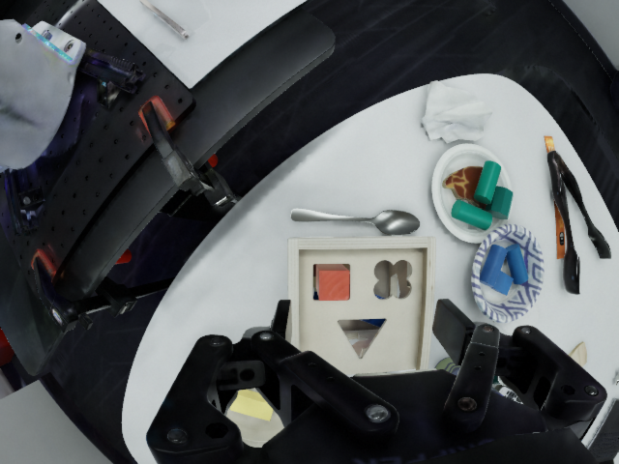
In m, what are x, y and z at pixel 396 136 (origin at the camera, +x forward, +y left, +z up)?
(0.407, -0.127, 0.140)

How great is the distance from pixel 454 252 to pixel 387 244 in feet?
0.680

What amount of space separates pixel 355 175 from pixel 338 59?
1032 millimetres

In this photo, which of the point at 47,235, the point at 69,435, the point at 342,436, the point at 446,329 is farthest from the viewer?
the point at 69,435

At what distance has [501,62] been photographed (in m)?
1.184

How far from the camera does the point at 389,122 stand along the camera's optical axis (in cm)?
40.7

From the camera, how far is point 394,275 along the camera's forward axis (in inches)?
14.50

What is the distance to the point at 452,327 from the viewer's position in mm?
130

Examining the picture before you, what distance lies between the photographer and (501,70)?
118.3 cm

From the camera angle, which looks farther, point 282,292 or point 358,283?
point 282,292

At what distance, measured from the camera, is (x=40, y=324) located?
254 mm

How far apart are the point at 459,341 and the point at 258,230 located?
0.320m

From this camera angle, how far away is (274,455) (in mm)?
56

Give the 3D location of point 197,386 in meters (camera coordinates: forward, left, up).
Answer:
(0.076, 0.033, -0.046)

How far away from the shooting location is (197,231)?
1.145 metres

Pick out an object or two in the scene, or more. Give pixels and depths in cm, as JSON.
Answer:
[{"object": "dark green block", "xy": [500, 206], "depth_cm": 36.9}, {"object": "spoon", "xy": [391, 219], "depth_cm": 40.3}, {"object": "blue cylinder block", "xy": [496, 256], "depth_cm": 37.9}, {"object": "crumpled tissue", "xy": [455, 117], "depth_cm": 37.6}]

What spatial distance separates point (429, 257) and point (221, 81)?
26.5cm

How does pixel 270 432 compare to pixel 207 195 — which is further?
pixel 270 432
